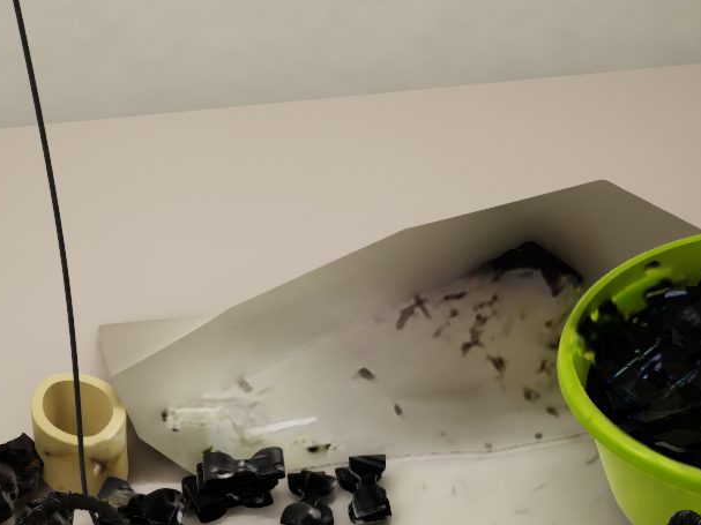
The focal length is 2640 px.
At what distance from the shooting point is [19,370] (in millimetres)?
2276

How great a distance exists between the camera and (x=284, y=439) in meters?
2.176

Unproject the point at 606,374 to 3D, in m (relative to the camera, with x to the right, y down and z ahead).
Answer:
(0.205, 0.090, 2.116)

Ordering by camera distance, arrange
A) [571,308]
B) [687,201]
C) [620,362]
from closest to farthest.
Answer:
[620,362]
[571,308]
[687,201]

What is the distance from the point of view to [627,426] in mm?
2062

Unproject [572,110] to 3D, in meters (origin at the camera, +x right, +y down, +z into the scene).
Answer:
(0.218, -0.150, 2.607)

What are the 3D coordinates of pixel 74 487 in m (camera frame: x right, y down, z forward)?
(-0.224, 0.182, 2.134)

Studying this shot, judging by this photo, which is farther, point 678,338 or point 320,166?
point 320,166

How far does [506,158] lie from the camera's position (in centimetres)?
253.9

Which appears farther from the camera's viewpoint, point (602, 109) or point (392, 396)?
point (602, 109)

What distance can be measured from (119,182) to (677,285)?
22.64 inches

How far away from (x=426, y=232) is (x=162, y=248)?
30.2 centimetres

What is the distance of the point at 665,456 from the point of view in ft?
6.473

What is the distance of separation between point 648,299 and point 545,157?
360 mm

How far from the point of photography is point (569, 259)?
2.290 m

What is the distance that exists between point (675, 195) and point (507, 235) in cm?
28.3

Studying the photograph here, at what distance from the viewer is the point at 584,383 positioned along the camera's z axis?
2.120 meters

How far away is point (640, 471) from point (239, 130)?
70.9 cm

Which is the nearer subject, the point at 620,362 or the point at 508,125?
the point at 620,362

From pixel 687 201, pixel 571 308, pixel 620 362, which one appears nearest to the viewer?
pixel 620 362

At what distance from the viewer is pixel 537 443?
2.203m

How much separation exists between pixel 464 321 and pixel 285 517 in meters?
0.254

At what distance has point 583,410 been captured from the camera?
2.032m
